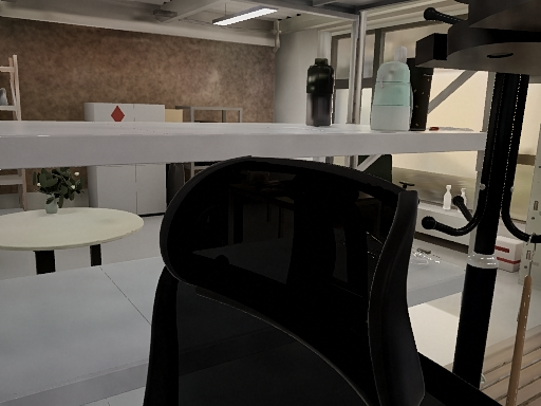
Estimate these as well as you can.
- the pale green white bottle located at column 389, row 90 depth (from camera) (cm): 122
- 3D distance between the white cord coil located at column 417, row 259 and pixel column 48, row 149 (cm): 114
- estimated depth of the light brown clothes hanger located at column 522, row 314 (cm): 73
- distance from camera to the dark bottle located at column 322, row 99 (cm): 146
- distance camera to the white cord coil located at column 417, row 259 (cm): 151
